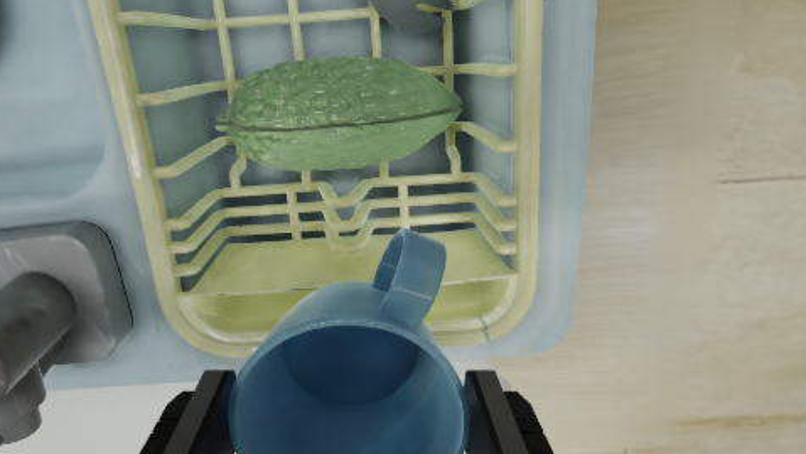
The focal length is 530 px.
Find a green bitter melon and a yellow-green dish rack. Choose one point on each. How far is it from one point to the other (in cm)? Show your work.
Green bitter melon: pixel (361, 98), depth: about 19.6 cm
Yellow-green dish rack: pixel (238, 277), depth: about 20.9 cm
Gap in the image plane: about 8.3 cm
Depth gap = 20.9 - 19.6 = 1.3 cm
Total distance = sqrt(gap in the image plane^2 + depth gap^2) = sqrt(8.3^2 + 1.3^2) = 8.4 cm
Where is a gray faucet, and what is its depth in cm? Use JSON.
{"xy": [49, 294], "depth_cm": 17.9}
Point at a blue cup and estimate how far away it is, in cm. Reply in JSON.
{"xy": [356, 368], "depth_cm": 16.9}
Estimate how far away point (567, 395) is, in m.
0.323
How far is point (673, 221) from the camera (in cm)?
28.4
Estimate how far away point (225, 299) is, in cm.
22.1
